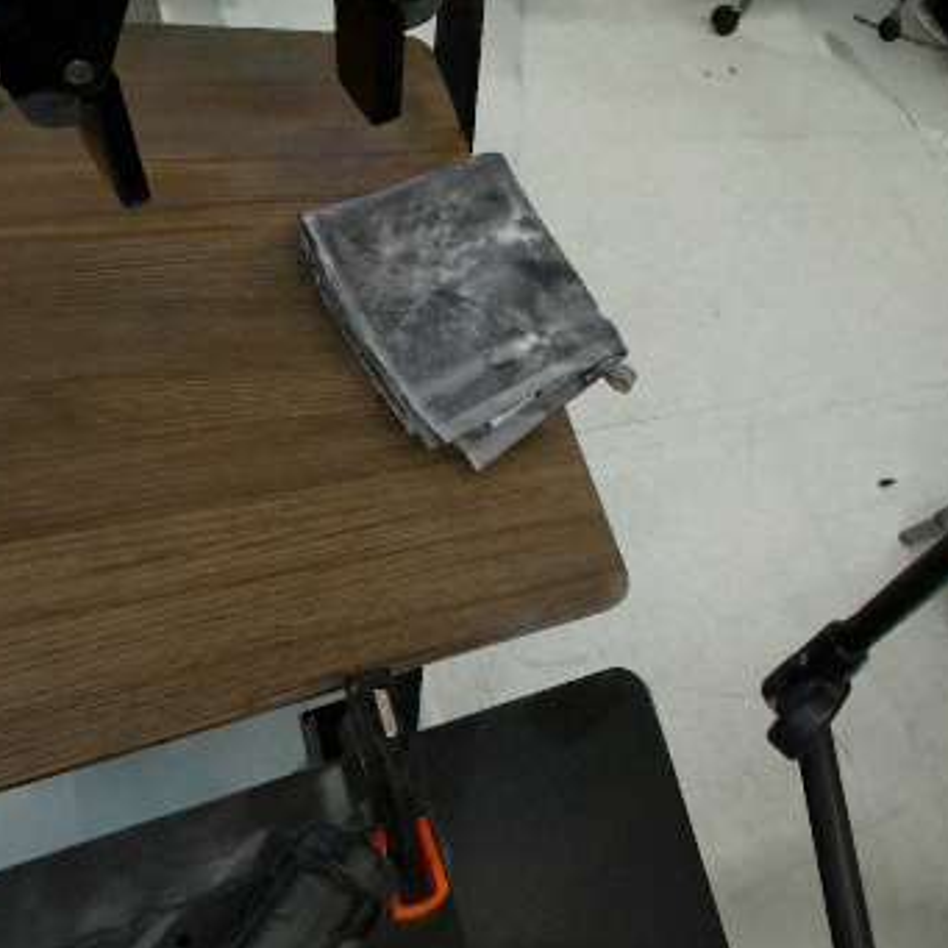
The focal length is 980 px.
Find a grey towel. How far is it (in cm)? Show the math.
Location: (479, 315)
Edge pixels: (390, 186), (538, 425)
Size in pixels = √((538 − 390)² + (425 − 186)²) = 281 px
Real size ≈ 17.7 cm
Distance from the camera = focal length × real size ÷ size in pixels = 980 × 17.7 ÷ 281 = 61.7 cm
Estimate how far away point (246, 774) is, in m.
1.083
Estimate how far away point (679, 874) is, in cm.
51.3
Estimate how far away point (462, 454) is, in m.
0.575
